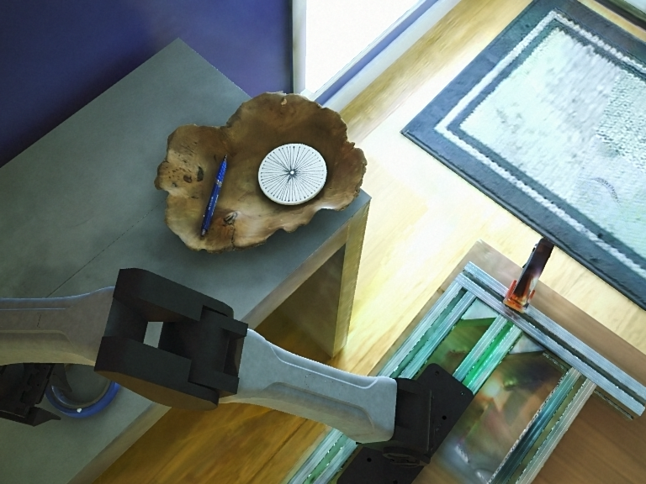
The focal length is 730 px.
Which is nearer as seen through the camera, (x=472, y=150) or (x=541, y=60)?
(x=472, y=150)

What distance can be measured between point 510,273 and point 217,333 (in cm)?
53.9

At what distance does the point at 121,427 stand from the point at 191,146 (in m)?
0.419

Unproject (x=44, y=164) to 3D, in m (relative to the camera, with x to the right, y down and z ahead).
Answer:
(-0.431, -0.120, 1.130)

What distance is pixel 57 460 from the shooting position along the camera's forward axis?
94.2cm

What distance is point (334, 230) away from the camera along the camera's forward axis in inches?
43.01

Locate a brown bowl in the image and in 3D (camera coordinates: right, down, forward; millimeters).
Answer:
(189, 167), at (-199, -111, 1092)

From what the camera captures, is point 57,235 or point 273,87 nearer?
point 57,235

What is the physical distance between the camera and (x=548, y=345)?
37.97 inches

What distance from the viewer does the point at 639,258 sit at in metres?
1.913

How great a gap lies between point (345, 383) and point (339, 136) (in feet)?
1.610

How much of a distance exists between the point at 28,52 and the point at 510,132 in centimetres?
139.6

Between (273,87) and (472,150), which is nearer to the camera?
(273,87)

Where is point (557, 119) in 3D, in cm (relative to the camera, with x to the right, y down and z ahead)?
(67.2, -35.1, 209.6)

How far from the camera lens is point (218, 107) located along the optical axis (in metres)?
1.182

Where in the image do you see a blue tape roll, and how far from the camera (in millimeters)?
[58,402], 948 millimeters

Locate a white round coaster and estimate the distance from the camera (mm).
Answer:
(283, 170), 1110 mm

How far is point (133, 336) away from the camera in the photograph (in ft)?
2.076

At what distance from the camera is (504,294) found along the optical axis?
99.4 cm

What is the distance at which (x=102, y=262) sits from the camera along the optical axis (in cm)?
106.1
